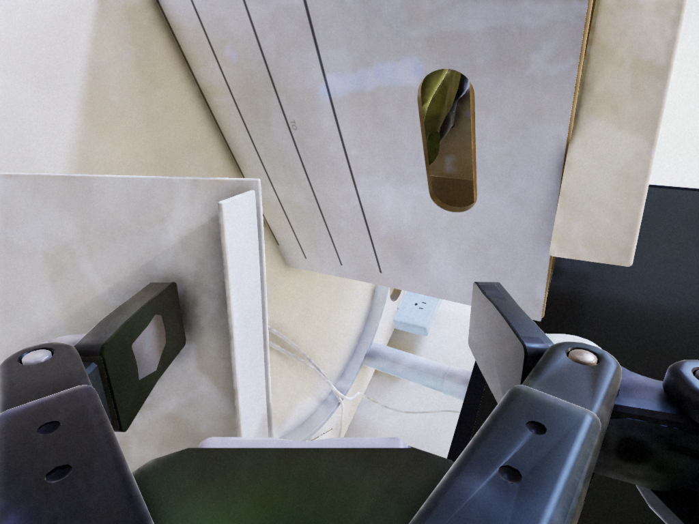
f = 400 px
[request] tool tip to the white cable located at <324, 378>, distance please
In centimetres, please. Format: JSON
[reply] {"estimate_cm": 39.6}
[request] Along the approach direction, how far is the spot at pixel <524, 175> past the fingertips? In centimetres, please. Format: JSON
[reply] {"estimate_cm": 12.6}
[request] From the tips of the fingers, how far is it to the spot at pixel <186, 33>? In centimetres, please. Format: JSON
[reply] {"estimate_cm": 24.9}
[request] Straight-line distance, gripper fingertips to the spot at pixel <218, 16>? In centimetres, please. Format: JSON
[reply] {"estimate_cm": 22.4}
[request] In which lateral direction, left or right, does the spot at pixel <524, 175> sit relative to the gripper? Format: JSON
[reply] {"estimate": "right"}
